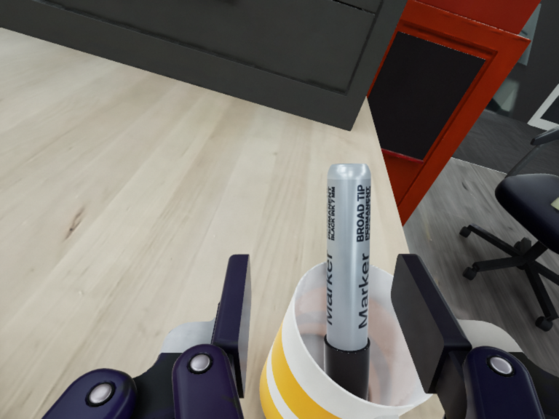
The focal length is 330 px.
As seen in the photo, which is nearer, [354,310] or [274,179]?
[354,310]

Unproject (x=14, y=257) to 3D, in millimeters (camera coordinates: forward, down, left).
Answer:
(219, 32, 175)

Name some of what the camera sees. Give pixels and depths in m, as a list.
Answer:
- grey pen (345, 253): 0.153 m

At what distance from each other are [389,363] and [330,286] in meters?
0.066

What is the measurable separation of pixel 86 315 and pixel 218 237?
110mm

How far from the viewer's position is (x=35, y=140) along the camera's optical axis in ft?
1.024

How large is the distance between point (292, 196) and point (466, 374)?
28.4cm

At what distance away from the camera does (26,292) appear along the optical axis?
0.204m

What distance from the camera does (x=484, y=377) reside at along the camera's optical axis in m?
0.067

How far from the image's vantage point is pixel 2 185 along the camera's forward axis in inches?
10.31

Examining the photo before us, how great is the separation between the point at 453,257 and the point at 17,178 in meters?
1.941

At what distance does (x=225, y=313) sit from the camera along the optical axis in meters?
0.086

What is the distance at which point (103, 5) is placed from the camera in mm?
450

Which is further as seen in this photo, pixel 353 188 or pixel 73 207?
pixel 73 207

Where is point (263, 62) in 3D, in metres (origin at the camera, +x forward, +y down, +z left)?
(0.472, -0.211, 0.022)

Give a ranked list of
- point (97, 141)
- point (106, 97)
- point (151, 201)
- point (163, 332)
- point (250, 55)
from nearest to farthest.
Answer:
1. point (163, 332)
2. point (151, 201)
3. point (97, 141)
4. point (106, 97)
5. point (250, 55)

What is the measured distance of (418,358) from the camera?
0.307 feet

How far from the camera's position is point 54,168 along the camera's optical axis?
291 mm
